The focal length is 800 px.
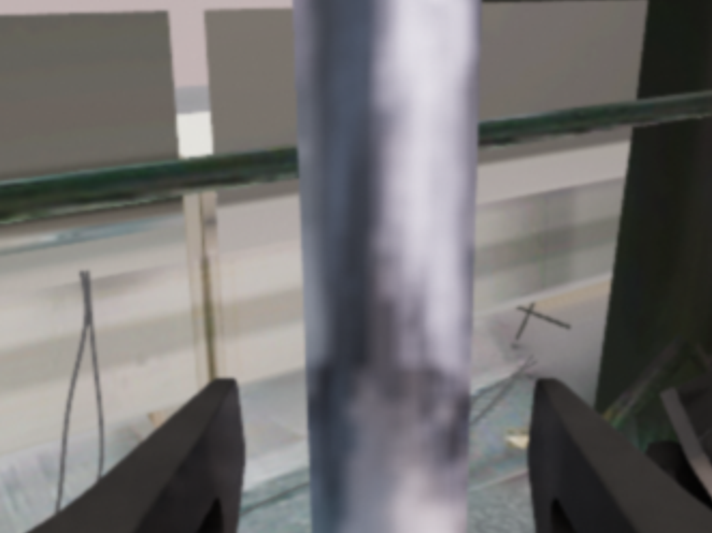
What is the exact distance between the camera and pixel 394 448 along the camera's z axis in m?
0.091

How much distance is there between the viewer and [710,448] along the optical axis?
14.3 centimetres

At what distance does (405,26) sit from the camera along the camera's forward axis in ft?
0.248

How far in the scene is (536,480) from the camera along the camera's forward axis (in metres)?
0.102

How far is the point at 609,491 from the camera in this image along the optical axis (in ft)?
0.233

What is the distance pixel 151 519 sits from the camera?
70mm

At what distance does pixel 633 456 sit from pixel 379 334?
28 millimetres

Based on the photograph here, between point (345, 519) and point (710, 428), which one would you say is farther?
point (710, 428)

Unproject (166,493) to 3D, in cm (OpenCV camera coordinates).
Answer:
(-1.7, 2.0, 7.3)

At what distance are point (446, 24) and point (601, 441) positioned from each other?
0.045 m

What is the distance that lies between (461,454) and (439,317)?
0.74 inches

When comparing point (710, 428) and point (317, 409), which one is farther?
point (710, 428)

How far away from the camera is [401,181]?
0.081 m

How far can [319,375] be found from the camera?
9.1 cm

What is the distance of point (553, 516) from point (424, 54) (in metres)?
0.055

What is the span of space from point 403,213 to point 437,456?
0.030m

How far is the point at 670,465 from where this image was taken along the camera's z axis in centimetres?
15.3

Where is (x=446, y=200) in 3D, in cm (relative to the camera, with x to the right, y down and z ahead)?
(0.9, -0.7, 8.2)

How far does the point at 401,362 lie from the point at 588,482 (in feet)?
0.075

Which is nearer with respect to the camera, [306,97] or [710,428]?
[306,97]

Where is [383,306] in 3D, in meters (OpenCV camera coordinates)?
(0.003, 0.004, 0.085)
